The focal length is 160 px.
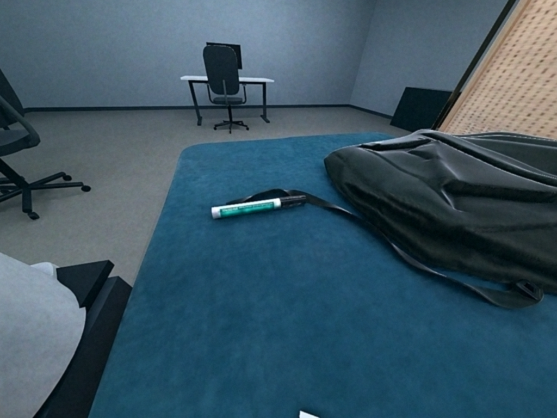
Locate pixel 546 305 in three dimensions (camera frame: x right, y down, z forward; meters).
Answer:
(0.272, 0.098, 0.167)

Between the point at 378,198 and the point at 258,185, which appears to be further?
the point at 258,185

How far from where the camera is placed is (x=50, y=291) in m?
0.135

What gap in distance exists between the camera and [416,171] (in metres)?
0.245

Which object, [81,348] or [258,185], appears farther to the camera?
[258,185]

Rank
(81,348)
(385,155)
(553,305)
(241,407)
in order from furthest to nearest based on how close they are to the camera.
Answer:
1. (385,155)
2. (553,305)
3. (81,348)
4. (241,407)

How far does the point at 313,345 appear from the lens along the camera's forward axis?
136mm

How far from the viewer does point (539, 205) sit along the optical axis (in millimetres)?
199

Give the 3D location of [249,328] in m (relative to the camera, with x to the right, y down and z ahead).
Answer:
(-0.025, 0.104, 0.143)

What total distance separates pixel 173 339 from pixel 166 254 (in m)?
0.093

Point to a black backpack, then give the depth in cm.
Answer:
(492, 216), 18.7 cm

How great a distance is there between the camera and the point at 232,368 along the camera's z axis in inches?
4.86

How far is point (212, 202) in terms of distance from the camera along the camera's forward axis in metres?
0.273

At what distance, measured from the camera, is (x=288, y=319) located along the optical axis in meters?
0.149

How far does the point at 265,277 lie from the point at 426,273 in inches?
7.28

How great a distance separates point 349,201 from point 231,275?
216mm

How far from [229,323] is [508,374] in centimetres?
22.3

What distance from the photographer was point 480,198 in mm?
213
